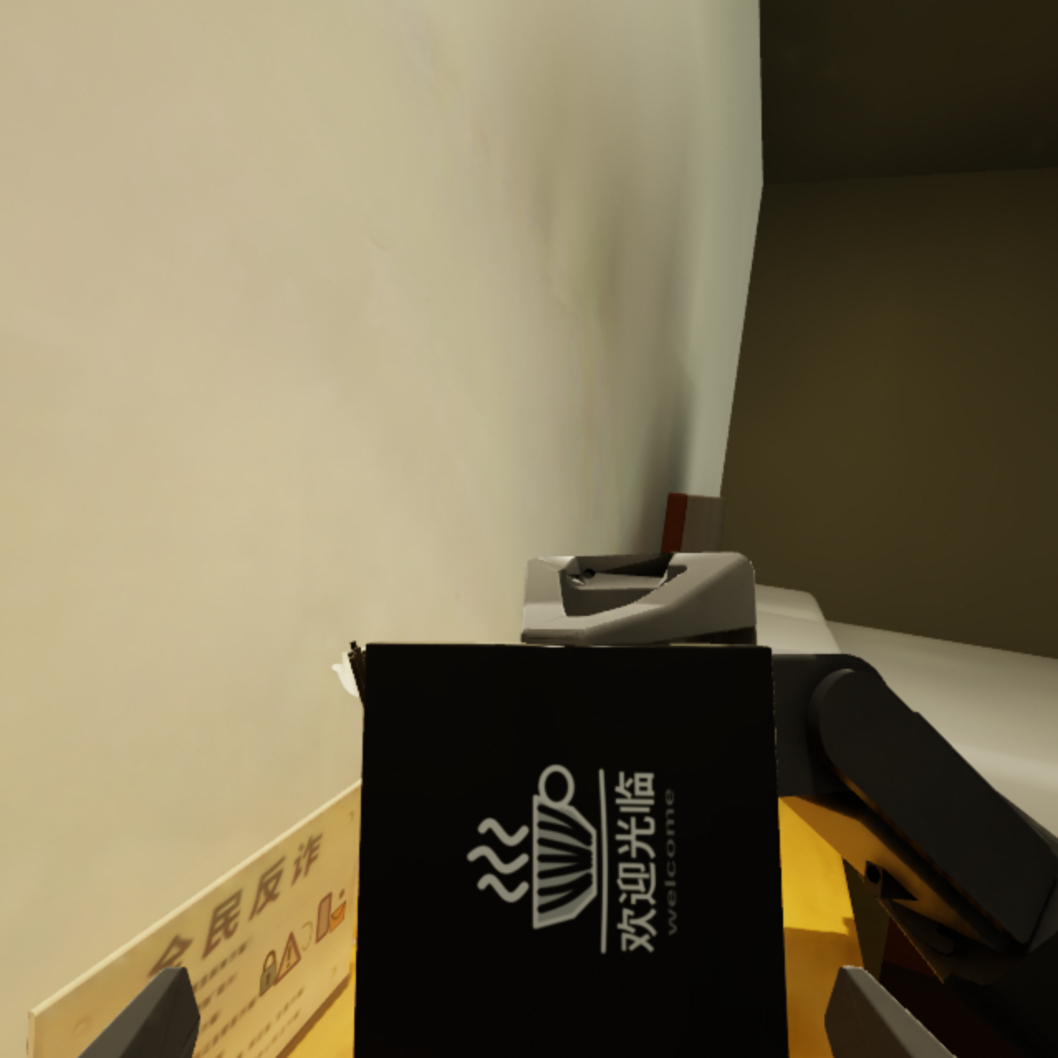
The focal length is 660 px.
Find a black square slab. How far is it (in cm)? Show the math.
Position in the image: (608, 868)
Edge pixels: (359, 864), (781, 870)
Span in pixels = sqrt((781 - 359)**2 + (870 - 864)**2) = 422 px
Real span ~ 7.8 cm
Depth = focal length * real span / span in pixels = 660 * 7.8 / 422 = 12.2 cm
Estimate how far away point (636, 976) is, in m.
0.120
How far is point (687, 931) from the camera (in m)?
0.120
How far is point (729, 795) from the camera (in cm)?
12.3
